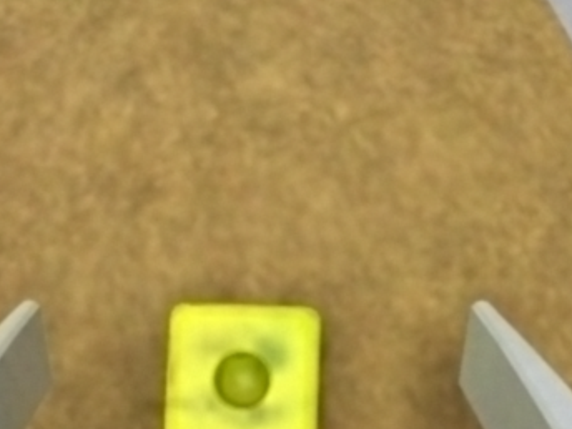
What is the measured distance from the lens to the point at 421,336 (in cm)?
17.2

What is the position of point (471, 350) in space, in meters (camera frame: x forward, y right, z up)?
(0.114, 0.034, -0.024)

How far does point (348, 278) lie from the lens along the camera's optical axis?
0.176 meters

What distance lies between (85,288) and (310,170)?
7.1cm

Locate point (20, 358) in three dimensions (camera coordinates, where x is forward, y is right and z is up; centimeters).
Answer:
(10.3, -4.5, -2.4)

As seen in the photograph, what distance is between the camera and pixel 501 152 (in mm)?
187

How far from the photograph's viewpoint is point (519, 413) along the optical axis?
0.090 m

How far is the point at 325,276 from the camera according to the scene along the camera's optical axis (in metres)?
0.176

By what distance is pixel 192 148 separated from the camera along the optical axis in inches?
7.28

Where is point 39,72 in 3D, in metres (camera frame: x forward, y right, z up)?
(0.191, -0.077, 0.045)

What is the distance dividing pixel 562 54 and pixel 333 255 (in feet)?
0.334

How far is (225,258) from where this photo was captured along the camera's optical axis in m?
0.177

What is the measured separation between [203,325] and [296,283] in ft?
0.139

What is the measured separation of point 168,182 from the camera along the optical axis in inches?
7.18

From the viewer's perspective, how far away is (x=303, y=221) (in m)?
0.180
